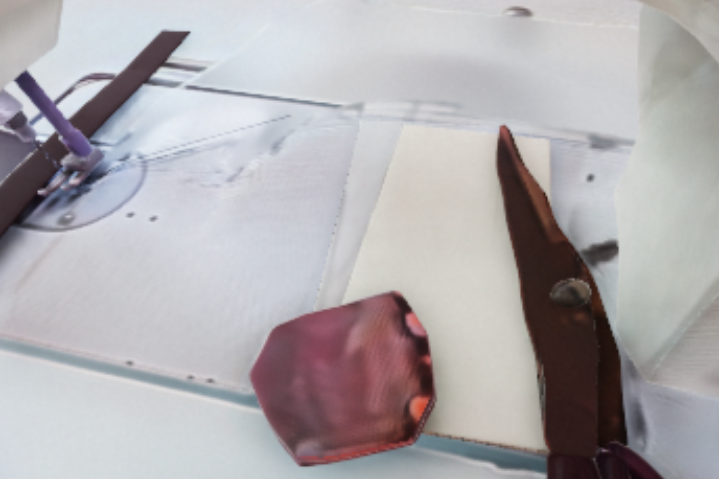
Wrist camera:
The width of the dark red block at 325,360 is 6.3 centimetres.
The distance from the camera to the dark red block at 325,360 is 15.9 centimetres.
